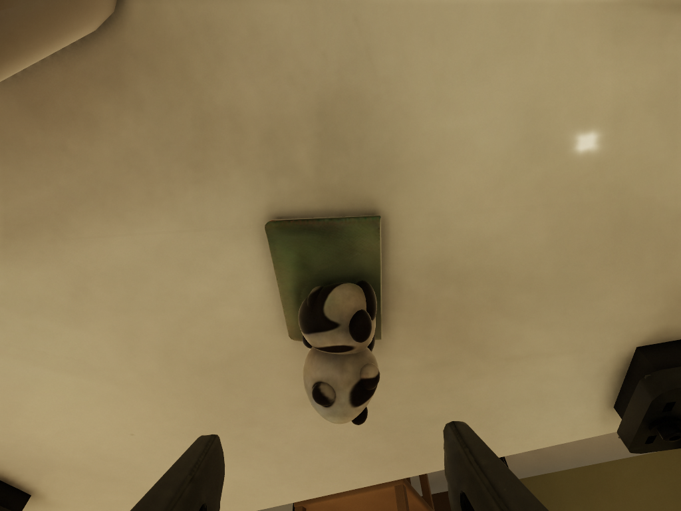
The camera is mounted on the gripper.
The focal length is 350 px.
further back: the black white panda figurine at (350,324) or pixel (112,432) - pixel (112,432)
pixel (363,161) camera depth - 123 mm
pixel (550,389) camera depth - 211 mm
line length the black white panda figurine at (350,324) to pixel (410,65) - 88 mm
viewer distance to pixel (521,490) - 68 mm
